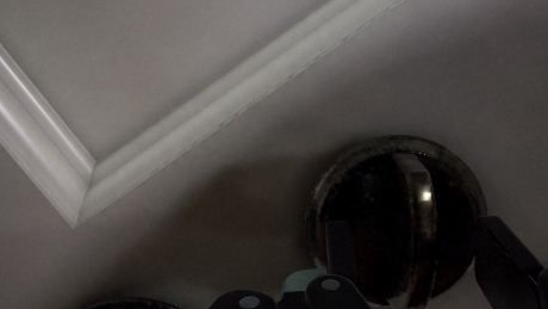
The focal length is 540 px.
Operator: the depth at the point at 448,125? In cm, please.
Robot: 17.7 cm or so.
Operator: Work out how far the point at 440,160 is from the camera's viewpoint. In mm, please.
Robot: That's 172 mm.
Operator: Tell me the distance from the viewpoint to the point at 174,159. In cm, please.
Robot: The camera is 18.6 cm from the point at 174,159.
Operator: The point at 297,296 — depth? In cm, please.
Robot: It's 13.0 cm away.
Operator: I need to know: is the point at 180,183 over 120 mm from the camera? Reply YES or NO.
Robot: YES
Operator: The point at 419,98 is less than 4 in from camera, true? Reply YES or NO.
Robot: NO
